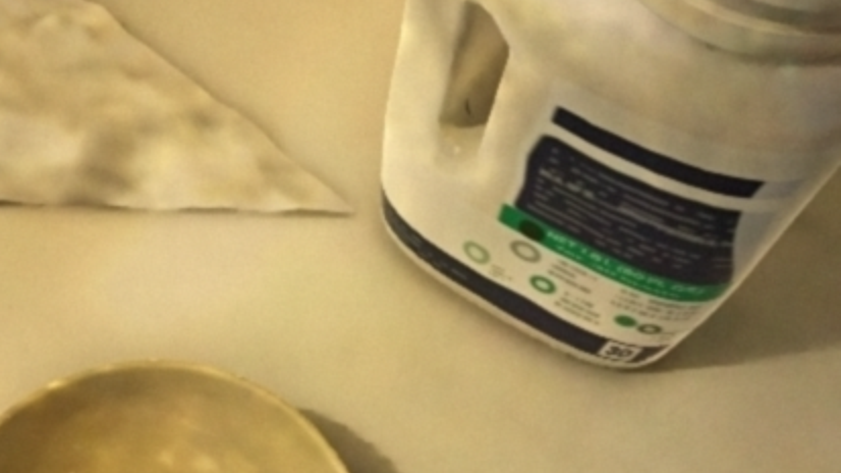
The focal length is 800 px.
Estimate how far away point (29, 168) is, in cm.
33.7
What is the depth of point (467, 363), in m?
0.312
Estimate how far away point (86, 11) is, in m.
0.351
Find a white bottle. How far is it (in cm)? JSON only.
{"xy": [556, 123], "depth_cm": 20.5}
